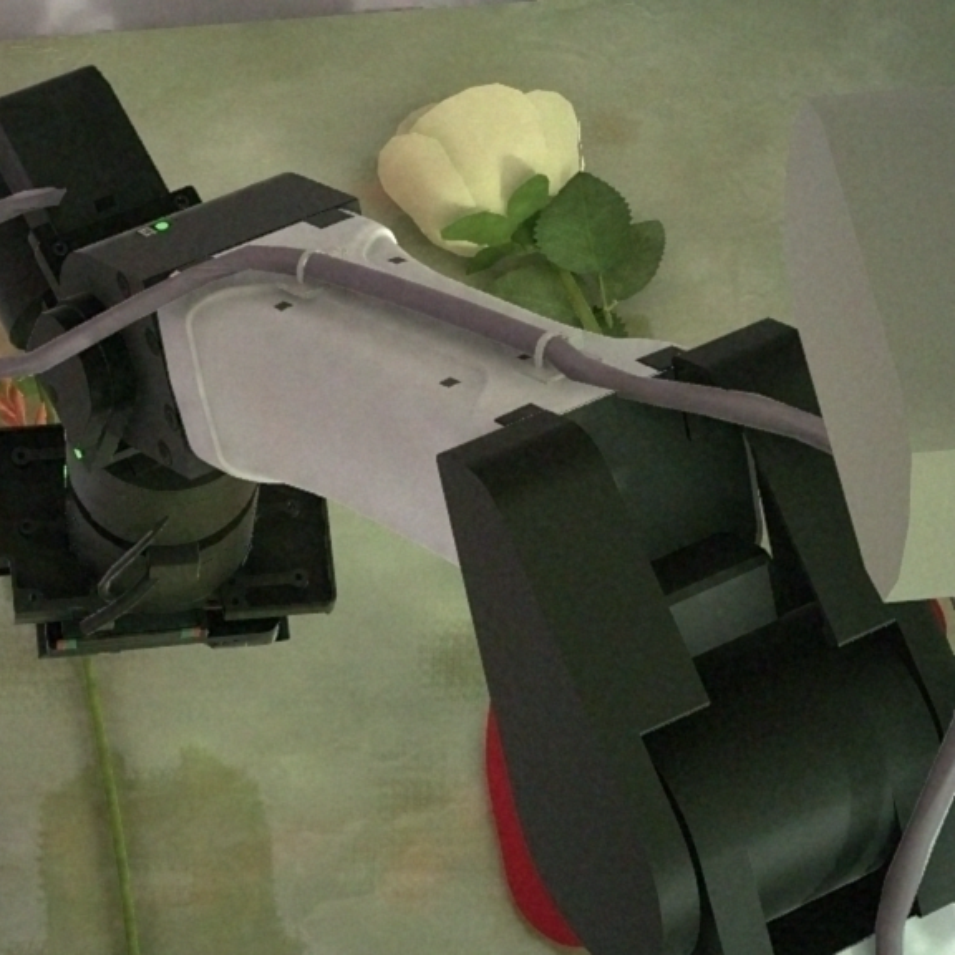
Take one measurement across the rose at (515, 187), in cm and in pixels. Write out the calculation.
Actual span ~ 9.8 cm
Edges: (431, 103), (626, 298)
Apparent span = sqrt((626 - 431)**2 + (298 - 103)**2) = 276 px
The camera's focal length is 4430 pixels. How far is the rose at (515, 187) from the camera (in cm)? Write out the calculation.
Depth = focal length * actual span / apparent span = 4430 * 9.8 / 276 = 157.3 cm
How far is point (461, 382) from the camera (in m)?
1.037
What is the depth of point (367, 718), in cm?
145.3
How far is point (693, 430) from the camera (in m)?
1.017
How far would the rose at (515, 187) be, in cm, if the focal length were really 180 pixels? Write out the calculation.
Depth = focal length * actual span / apparent span = 180 * 9.8 / 276 = 6.4 cm
